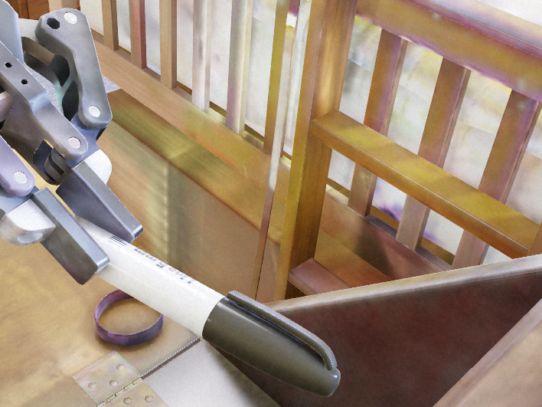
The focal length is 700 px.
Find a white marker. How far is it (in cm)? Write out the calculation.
Location: (184, 297)
Edges: (127, 293), (148, 254)
Span in pixels = √((148 - 127)² + (293 - 254)²) = 44 px
Real span ≈ 1.7 cm
Distance = focal length · real span / span in pixels = 700 · 1.7 / 44 = 27.0 cm
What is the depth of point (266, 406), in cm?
52.5
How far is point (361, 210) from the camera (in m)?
1.119
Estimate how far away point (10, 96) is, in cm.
27.7
